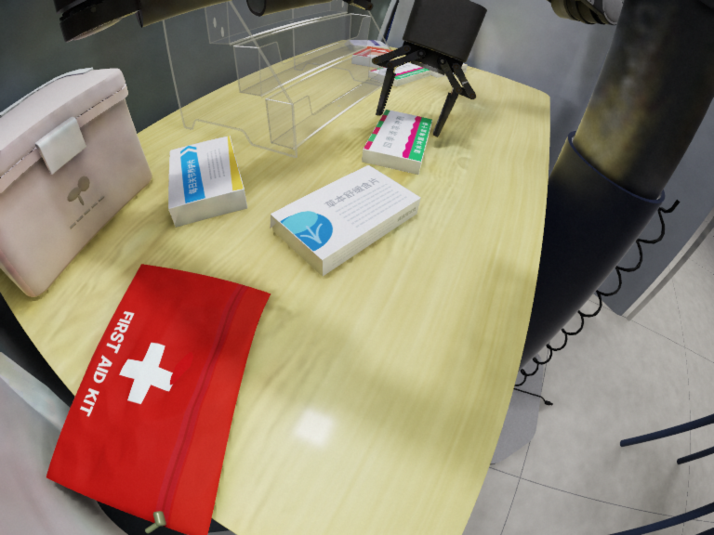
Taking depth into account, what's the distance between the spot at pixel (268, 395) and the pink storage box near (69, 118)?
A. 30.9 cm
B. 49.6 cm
A
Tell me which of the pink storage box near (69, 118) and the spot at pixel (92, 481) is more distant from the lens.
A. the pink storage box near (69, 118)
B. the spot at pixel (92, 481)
A
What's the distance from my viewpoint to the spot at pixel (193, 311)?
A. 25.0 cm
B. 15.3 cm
A
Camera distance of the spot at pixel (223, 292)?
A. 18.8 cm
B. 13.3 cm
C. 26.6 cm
C
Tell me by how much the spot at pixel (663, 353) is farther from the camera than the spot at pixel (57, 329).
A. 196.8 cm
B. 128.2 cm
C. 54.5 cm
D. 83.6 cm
D
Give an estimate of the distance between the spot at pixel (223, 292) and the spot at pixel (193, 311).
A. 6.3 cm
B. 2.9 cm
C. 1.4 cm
B
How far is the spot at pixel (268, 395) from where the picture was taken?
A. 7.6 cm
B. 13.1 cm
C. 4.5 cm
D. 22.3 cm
D
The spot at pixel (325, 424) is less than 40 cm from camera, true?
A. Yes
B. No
A
